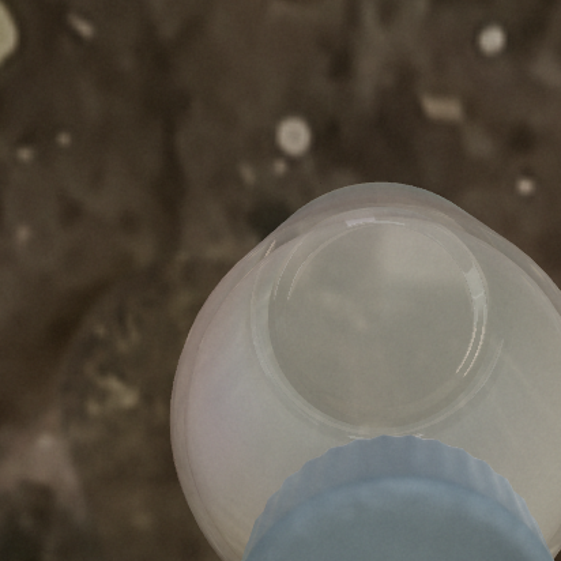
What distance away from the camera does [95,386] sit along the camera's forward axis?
26.8 centimetres

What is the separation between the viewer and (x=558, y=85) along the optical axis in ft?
0.81

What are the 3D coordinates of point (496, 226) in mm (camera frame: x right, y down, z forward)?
(55, -14, 253)

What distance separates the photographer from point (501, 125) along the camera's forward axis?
0.25 meters

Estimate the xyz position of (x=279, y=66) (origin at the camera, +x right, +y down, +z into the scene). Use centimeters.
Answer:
(0.0, -5.3, 25.3)

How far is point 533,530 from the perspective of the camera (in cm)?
8.5

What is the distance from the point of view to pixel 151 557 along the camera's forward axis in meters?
0.27

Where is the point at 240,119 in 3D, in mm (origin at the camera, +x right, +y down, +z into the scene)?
(-10, -40, 256)

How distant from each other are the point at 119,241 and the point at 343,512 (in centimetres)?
18.7

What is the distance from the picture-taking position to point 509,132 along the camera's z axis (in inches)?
9.84

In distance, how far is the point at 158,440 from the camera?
0.27m

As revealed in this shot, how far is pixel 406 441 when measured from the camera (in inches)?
3.72

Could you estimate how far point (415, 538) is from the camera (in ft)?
0.27
